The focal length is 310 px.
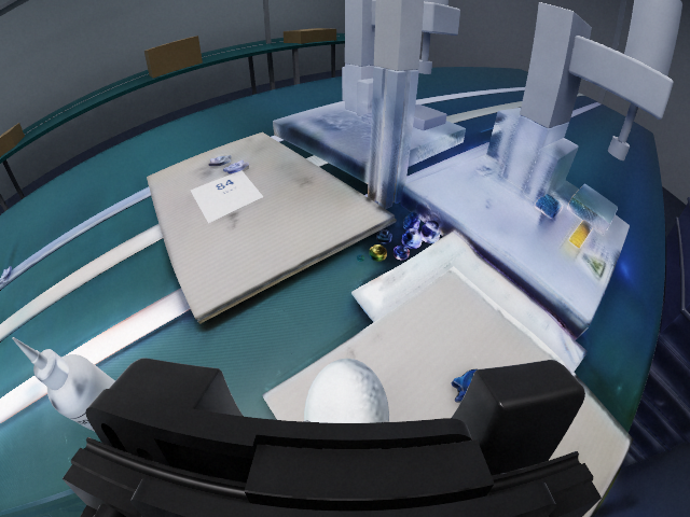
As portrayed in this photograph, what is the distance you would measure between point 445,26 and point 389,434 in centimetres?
62.4

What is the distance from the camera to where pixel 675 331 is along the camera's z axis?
0.401 metres

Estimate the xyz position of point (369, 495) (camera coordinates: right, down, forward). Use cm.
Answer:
(0.3, 2.6, 2.6)

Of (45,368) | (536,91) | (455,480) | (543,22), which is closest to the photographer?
(455,480)

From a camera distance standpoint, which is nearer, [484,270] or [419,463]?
[419,463]

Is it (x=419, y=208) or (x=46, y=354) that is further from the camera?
(x=419, y=208)

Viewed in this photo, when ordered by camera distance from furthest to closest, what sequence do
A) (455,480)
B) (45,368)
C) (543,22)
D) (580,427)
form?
(543,22) → (580,427) → (45,368) → (455,480)

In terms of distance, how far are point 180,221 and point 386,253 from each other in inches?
11.86

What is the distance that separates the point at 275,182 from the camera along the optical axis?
1.548ft

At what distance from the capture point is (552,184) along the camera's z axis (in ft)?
1.282

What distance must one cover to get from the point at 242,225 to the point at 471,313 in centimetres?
30.7

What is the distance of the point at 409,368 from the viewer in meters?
0.258

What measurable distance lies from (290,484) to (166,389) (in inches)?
1.03

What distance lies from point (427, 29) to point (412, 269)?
429mm

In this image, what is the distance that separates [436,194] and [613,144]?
299 mm

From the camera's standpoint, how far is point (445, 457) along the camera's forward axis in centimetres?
3.1

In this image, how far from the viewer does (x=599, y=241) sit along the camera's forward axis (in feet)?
1.128

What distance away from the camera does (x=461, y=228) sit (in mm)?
363

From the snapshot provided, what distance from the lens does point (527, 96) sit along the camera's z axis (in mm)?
344

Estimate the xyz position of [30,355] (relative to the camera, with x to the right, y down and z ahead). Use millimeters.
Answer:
(-212, 66, 119)

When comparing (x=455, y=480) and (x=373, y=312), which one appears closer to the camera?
(x=455, y=480)

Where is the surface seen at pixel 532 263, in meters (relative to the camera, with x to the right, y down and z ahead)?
(0.221, 0.006, 0.314)

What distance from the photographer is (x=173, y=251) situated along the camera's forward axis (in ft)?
1.188
